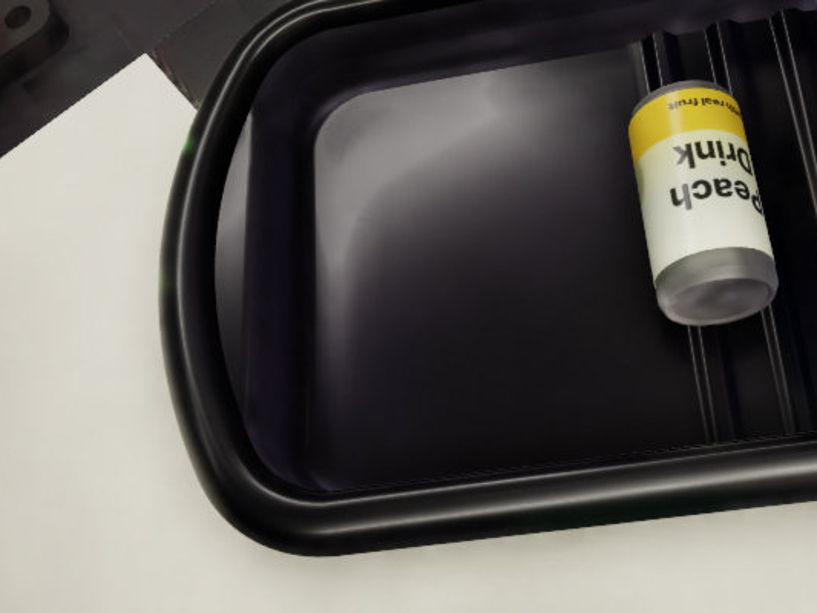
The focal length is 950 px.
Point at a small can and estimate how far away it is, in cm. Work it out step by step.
Pixel: (719, 206)
Edge pixels: (676, 83), (724, 323)
Apparent span = √((724 - 676)² + (323 - 83)²) = 245 px
Real span ≈ 5.8 cm
Distance from the camera = focal length × real span / apparent span = 950 × 5.8 / 245 = 22.5 cm
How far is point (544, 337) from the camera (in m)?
0.237
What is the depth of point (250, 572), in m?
0.230
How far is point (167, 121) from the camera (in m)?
0.289
